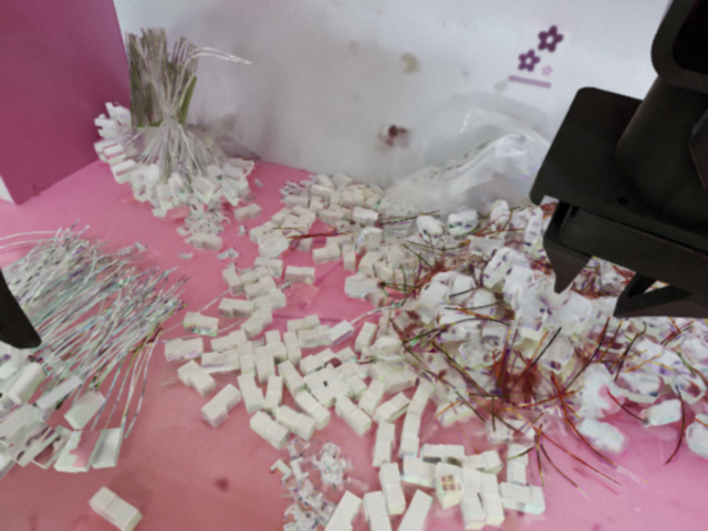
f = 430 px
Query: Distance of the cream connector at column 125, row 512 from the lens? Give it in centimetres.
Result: Approximately 21.9 cm
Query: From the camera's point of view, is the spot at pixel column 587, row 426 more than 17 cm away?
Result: Yes
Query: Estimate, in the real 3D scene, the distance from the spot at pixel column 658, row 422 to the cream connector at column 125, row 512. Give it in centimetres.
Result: Approximately 32.6 cm
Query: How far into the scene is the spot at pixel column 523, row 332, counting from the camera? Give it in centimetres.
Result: Approximately 28.5 cm
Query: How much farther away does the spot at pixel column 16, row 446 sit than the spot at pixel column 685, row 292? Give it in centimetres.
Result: Approximately 6.2 cm
